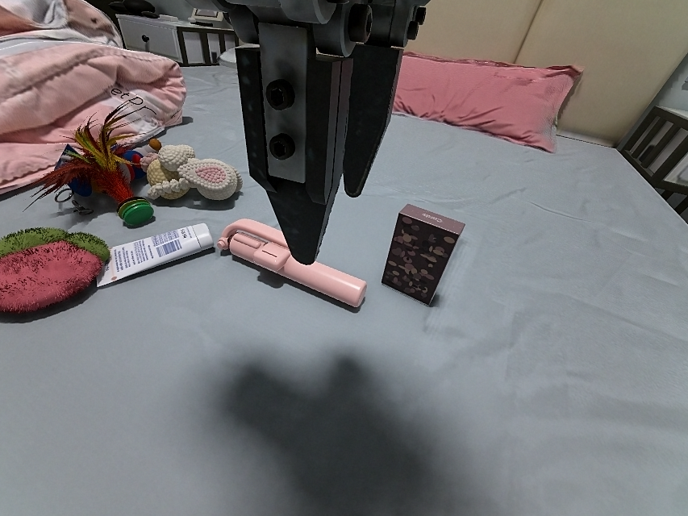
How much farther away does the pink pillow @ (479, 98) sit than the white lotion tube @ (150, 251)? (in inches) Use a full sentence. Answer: The pink pillow @ (479, 98) is more remote from the camera than the white lotion tube @ (150, 251) by 26.0 in.
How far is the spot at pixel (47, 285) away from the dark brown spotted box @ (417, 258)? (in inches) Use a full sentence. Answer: The distance separating the spot at pixel (47, 285) and the dark brown spotted box @ (417, 258) is roughly 12.6 in.
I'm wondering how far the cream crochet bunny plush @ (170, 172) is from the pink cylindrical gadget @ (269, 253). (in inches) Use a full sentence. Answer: As the crow flies, the pink cylindrical gadget @ (269, 253) to the cream crochet bunny plush @ (170, 172) is 8.5 in.
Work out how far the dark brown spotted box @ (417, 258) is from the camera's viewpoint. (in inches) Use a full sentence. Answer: In camera coordinates, the dark brown spotted box @ (417, 258) has a depth of 10.6 in.
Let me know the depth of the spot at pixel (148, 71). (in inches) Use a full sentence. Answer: Seen from the camera, the spot at pixel (148, 71) lies at a depth of 21.8 in.
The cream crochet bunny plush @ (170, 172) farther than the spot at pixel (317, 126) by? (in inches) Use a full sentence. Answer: The depth gap between the spot at pixel (317, 126) and the farther cream crochet bunny plush @ (170, 172) is 12.5 in.
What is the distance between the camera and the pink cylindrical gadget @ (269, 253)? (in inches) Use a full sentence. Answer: The camera's distance to the pink cylindrical gadget @ (269, 253) comes out to 11.0 in.
